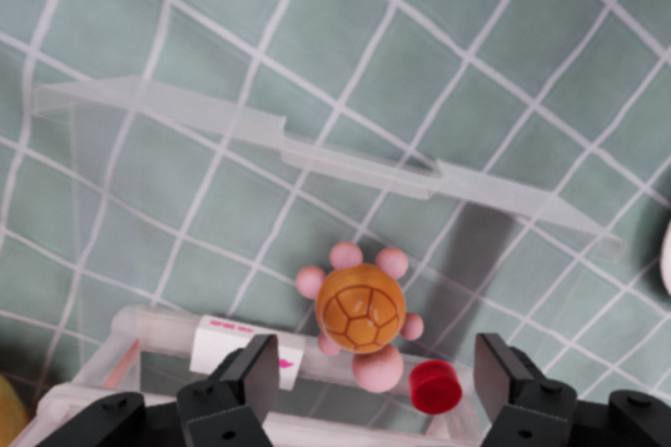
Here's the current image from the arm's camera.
Operator: In the wrist camera image, does the gripper need to move up or down to point straight at the red cap?
a. up
b. down
Robot: b
Operator: Left of the end effector or right of it, where's the turtle toy at pixel column 342, row 297?
a. right
b. left
Robot: b
Operator: Need the vertical delta between the gripper's pointing axis and pixel column 10, row 179 in end-effector coordinates.
a. 6 centimeters up
b. 6 centimeters down
Robot: a
Operator: how far to strafe and how far to raise or lower to aim at pixel column 566, row 105
a. 9 centimeters left and 10 centimeters up
b. 9 centimeters right and 10 centimeters down
c. 9 centimeters right and 10 centimeters up
d. 9 centimeters left and 10 centimeters down
Robot: c
Operator: How far ahead, along the approach direction, is the turtle toy at pixel column 342, row 297 from the gripper fingers?
a. 3 centimeters
b. 5 centimeters
c. 9 centimeters
d. 2 centimeters
Robot: b
Operator: How far away does the red cap sit from the point where this was shot?
a. 51 centimeters
b. 26 centimeters
Robot: b
Operator: How much farther forward along the gripper's pointing direction is pixel column 566, row 105 than the fingertips?
a. 9 centimeters
b. 7 centimeters
Robot: b
